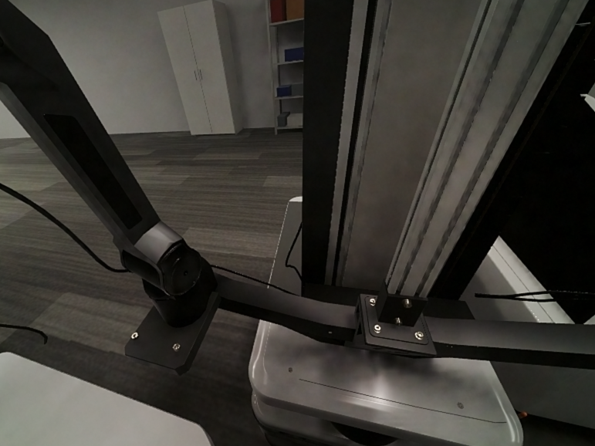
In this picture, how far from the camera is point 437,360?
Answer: 19.9 inches from the camera.
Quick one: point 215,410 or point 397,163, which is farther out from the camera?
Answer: Probably point 215,410.
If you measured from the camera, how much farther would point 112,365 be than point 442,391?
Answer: My estimate is 19.1 inches.
